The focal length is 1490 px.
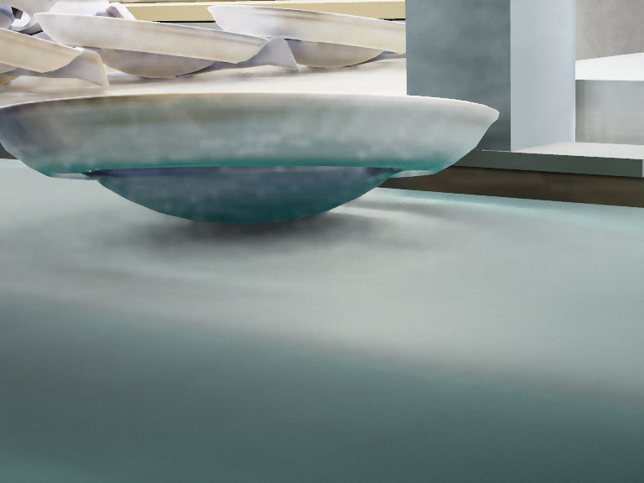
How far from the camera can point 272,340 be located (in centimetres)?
27.8

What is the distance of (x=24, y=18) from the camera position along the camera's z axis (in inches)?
38.33

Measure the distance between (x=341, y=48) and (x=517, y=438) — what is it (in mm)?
676

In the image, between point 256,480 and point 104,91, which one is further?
point 104,91

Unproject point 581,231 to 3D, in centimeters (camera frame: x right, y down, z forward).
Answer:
(6.7, -0.2, 38.4)

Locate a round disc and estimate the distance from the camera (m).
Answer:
(246, 157), 0.343 m

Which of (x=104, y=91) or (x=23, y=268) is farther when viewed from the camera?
(x=104, y=91)

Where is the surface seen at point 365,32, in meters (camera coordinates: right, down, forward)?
(0.025, -0.120, 0.854)

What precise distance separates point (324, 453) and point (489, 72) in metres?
0.243

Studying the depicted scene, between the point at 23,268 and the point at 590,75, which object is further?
the point at 590,75

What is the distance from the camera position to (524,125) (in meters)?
0.439

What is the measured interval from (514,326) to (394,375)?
0.133 feet

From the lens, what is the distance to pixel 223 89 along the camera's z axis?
76.9cm

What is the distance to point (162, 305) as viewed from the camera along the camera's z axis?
311mm

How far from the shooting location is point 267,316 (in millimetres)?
298

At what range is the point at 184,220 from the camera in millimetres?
423

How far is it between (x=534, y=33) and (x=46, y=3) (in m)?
0.545

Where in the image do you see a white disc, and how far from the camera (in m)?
[201,48], 0.810 m

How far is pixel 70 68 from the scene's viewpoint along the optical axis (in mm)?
764
